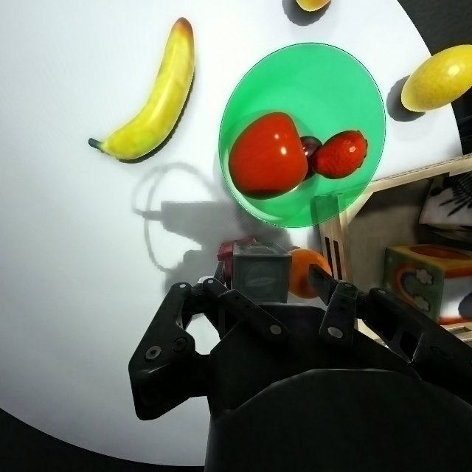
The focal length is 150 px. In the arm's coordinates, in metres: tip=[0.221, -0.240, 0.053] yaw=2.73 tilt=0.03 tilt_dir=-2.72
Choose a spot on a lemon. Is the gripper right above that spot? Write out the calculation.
Lemon: pixel (451, 83)
Going straight down, the gripper lands at: (261, 257)
Gap right in the image: about 0.188 m
Gap up in the image: about 0.192 m
Image right, in the arm's axes = (cos(yaw), sin(yaw)) = (cos(2.73), sin(2.73)) = (-0.916, 0.400)
Image up, in the arm's axes = (-sin(yaw), cos(yaw)) = (-0.400, -0.916)
Move = gap right * image right + gap up * image up = 0.188 * (-0.916, 0.400) + 0.192 * (-0.400, -0.916) = (-0.249, -0.101) m
Goal = tip + move = (0.221, -0.240) + (-0.249, -0.101) = (-0.028, -0.341) m
Distance to move = sqrt((-0.249)^2 + (-0.101)^2) = 0.269 m
Lined up (within 0.02 m)? 0.269 >= 0.02, so no
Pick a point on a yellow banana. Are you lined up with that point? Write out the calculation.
Yellow banana: pixel (178, 47)
Going straight down, the gripper lands at: (261, 257)
Gap right in the image: about -0.099 m
Gap up in the image: about 0.226 m
Image right, in the arm's axes = (cos(yaw), sin(yaw)) = (cos(2.73), sin(2.73)) = (-0.916, 0.400)
Image up, in the arm's axes = (-sin(yaw), cos(yaw)) = (-0.400, -0.916)
Move = gap right * image right + gap up * image up = -0.099 * (-0.916, 0.400) + 0.226 * (-0.400, -0.916) = (0.000, -0.247) m
Goal = tip + move = (0.221, -0.240) + (0.000, -0.247) = (0.221, -0.487) m
Distance to move = sqrt(0.000^2 + (-0.247)^2) = 0.247 m
Lined up (within 0.02 m)? 0.247 >= 0.02, so no
